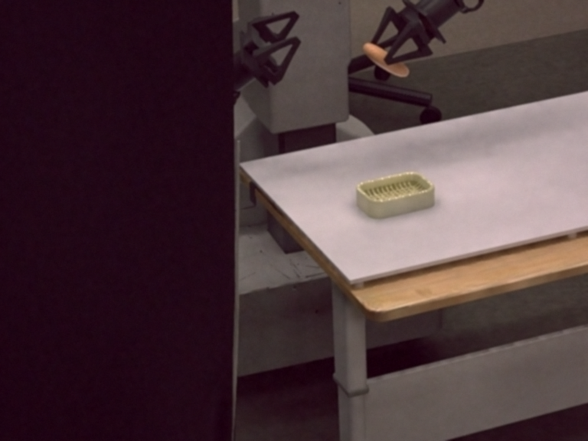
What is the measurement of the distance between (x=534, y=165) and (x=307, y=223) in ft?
1.47

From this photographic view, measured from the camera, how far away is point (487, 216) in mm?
3029

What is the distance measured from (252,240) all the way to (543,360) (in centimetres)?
79.6

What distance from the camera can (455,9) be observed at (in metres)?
3.05

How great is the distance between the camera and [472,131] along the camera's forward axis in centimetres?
334.4

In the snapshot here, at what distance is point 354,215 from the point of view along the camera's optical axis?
3.05 metres

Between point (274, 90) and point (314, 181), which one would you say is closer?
point (314, 181)

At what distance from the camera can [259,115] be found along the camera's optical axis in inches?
142.41

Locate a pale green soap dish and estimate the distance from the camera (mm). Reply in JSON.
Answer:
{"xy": [390, 198], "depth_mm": 3028}

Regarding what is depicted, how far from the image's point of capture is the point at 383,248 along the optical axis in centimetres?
294.1

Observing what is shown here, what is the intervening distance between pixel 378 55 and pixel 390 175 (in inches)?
8.41

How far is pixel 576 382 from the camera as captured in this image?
324.4cm

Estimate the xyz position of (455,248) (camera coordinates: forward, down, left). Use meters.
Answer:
(2.930, 0.045, -0.261)

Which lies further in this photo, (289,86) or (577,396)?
(289,86)

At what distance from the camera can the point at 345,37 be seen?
3.52 meters

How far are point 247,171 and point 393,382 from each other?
0.46m

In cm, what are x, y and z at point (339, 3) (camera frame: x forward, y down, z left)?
(349.1, -41.8, -8.8)

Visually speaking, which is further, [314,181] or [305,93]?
[305,93]
